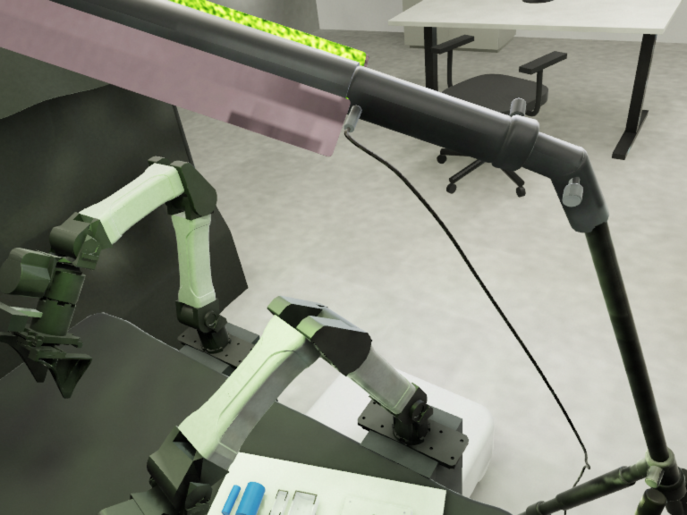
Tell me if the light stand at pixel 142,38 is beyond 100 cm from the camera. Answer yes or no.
no
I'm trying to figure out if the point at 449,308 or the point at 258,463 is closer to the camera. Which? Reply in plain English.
the point at 258,463
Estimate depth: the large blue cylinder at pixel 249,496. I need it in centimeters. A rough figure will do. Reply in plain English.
I'd say 93 cm.
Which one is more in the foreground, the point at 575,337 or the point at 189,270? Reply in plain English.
I'd say the point at 189,270.
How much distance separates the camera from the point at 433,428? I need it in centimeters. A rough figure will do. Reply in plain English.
Approximately 103 cm.
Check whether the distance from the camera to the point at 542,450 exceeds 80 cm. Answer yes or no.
yes
